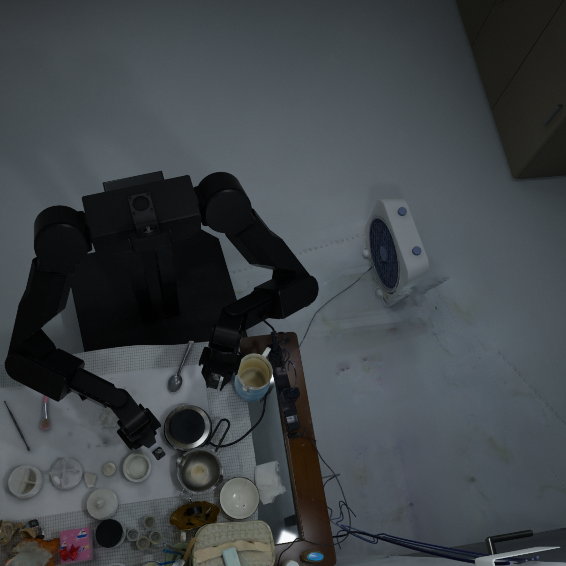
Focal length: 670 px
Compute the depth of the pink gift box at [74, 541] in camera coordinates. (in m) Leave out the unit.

1.77

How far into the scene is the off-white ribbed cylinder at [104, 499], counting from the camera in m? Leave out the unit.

1.82

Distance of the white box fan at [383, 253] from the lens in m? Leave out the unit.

2.83

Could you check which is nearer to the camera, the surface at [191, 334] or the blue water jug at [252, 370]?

blue water jug at [252, 370]

